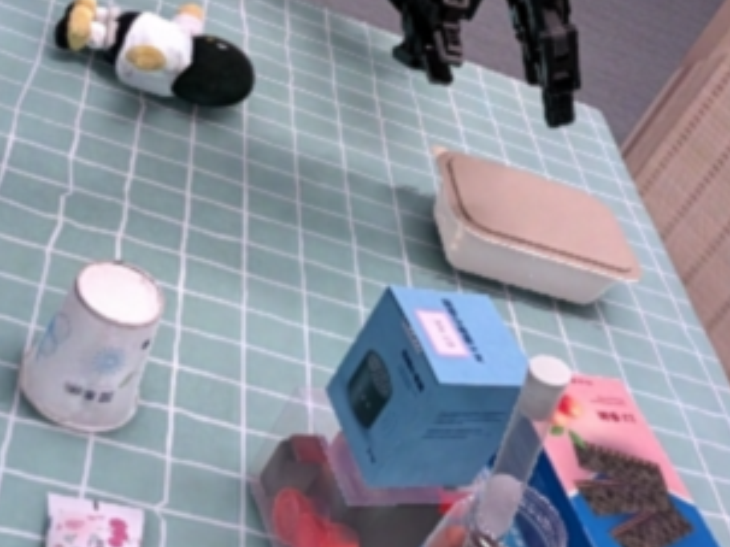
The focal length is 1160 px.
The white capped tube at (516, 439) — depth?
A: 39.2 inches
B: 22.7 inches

B

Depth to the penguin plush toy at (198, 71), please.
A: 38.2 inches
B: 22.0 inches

A

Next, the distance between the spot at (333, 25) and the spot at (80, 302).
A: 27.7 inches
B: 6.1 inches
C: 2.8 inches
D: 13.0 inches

A

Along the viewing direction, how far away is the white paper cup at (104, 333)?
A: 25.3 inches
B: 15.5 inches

A

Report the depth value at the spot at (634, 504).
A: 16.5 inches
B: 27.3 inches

B

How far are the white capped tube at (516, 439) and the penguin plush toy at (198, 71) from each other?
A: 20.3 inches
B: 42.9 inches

A

